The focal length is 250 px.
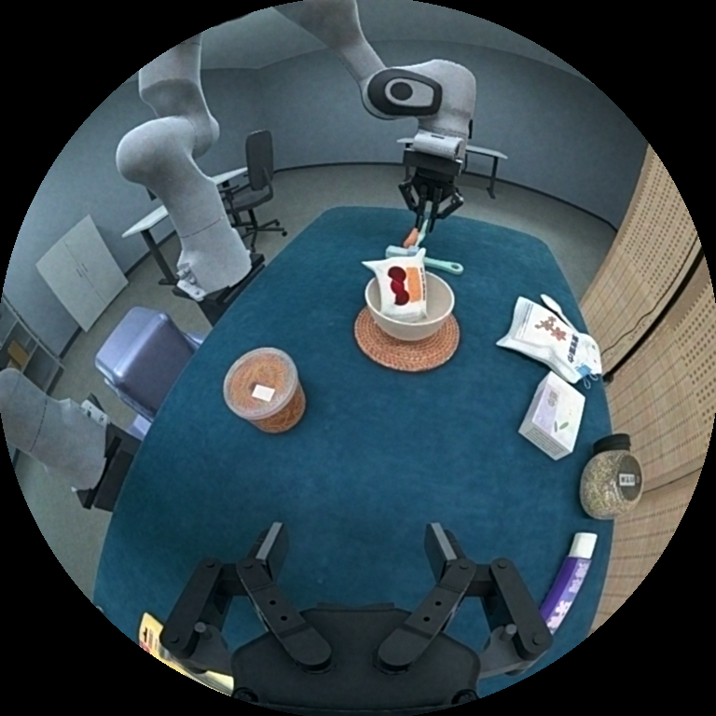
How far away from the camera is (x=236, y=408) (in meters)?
0.240

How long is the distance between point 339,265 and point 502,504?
49.7cm

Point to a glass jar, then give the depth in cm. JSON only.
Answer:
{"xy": [602, 490], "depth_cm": 15.1}

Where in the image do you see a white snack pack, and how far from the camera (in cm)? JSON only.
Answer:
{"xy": [404, 286], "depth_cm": 32.7}

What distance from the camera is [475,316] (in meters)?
0.383

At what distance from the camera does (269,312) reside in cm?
42.2

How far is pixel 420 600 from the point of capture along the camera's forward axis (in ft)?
0.534

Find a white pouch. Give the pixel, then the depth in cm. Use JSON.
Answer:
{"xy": [534, 333], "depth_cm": 32.1}

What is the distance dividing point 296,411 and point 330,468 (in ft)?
0.251

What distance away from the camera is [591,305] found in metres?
0.769

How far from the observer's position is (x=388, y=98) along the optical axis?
0.700 feet

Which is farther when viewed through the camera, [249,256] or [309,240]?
[309,240]

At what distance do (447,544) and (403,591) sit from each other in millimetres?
158

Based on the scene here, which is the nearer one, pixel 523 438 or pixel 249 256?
pixel 523 438

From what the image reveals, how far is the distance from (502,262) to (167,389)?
0.839 meters

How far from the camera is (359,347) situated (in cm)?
36.1

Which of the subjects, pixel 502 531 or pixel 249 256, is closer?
pixel 502 531

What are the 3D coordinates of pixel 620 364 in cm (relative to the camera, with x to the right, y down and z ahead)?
(85.7, 2.0, 48.9)

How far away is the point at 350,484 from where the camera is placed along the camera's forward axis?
0.250 meters

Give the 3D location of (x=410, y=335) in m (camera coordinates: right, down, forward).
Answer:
(0.066, -0.029, 0.307)
